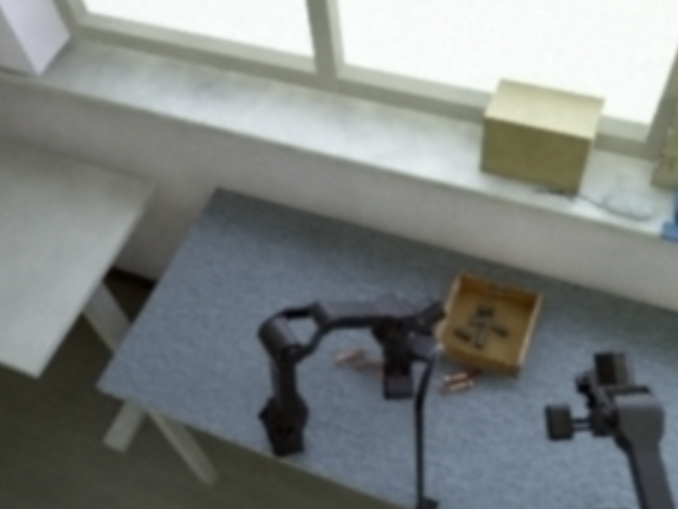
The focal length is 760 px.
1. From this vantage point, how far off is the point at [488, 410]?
That's 1.56 m.
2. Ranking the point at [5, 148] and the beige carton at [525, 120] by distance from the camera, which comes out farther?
The point at [5, 148] is more distant.
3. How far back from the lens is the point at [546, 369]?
That's 1.60 m.
